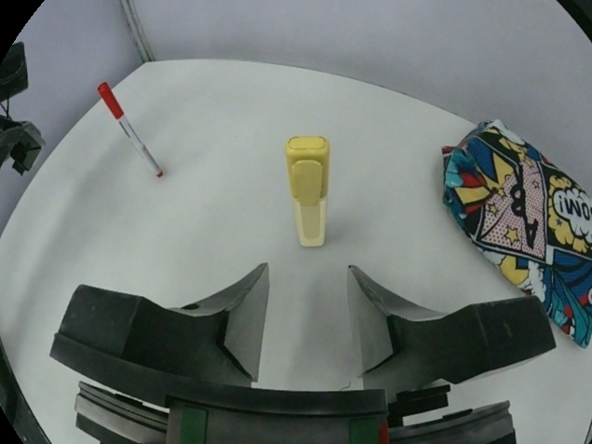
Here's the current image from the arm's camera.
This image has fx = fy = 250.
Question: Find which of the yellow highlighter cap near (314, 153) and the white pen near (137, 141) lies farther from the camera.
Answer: the white pen

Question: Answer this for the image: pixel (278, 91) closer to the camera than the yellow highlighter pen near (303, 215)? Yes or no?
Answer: no

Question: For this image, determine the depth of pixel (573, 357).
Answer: about 122 mm

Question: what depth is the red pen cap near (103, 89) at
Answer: about 160 mm

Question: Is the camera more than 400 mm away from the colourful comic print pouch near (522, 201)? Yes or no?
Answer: no

